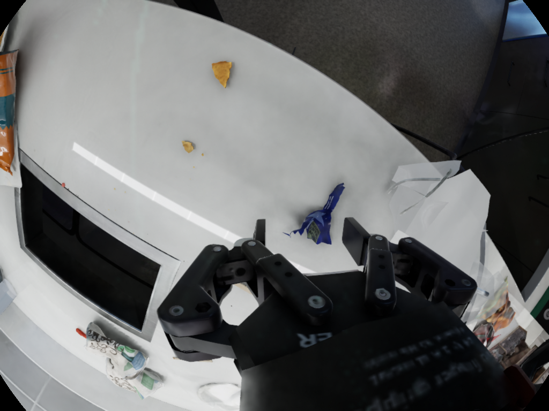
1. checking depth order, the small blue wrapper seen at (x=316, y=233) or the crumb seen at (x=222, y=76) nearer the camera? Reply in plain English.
The crumb is closer to the camera.
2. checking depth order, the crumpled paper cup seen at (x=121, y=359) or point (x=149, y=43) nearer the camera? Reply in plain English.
Point (x=149, y=43) is closer to the camera.
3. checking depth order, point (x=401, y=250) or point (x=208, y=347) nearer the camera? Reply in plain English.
Point (x=208, y=347) is closer to the camera.
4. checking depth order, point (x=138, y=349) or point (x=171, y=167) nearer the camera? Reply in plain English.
Point (x=171, y=167) is closer to the camera.
